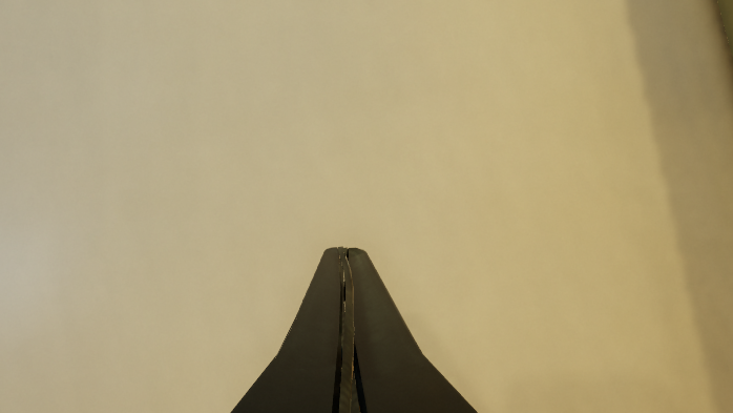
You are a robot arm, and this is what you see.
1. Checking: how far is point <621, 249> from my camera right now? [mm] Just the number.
169
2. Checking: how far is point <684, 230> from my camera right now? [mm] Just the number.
174
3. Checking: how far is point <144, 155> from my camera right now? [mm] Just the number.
150
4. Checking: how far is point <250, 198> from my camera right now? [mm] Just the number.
153
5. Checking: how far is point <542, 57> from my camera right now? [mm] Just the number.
180
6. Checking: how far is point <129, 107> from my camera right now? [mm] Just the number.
153
